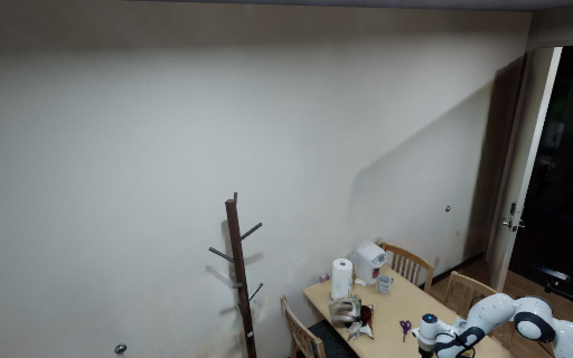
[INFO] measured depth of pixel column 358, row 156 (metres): 2.3
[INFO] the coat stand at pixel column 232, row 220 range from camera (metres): 1.5
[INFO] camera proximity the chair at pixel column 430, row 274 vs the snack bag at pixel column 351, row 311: snack bag
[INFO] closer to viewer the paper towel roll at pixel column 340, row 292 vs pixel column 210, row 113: pixel column 210, row 113
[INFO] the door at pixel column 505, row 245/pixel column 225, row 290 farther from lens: door at pixel column 505, row 245
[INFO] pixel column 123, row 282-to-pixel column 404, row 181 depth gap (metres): 0.9
